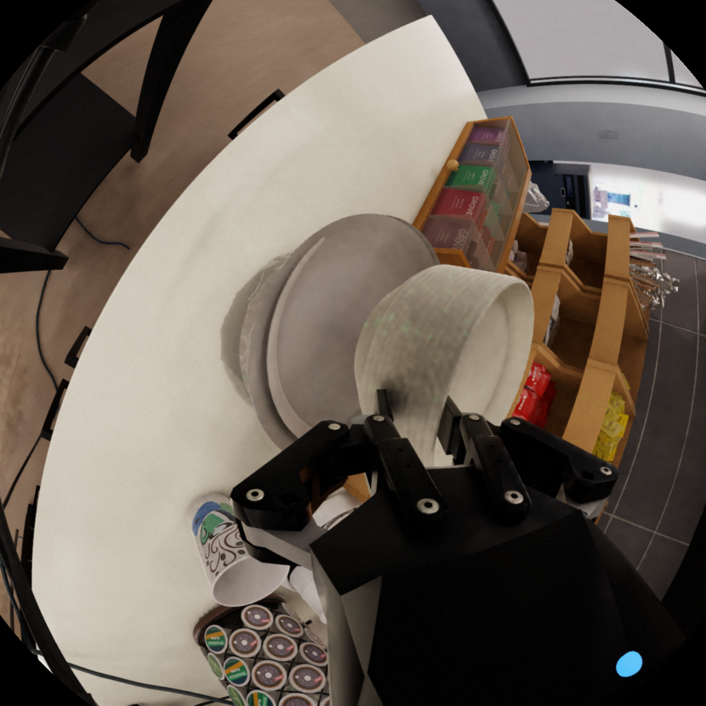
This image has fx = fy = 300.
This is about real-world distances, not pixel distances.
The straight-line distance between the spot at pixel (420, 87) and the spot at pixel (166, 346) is 49.9 cm.
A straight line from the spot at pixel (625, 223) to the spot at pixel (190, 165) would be 127.7 cm long.
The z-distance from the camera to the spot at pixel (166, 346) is 22.9 cm.
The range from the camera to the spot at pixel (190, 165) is 83.4 cm.
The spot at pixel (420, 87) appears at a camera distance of 33.7 cm.
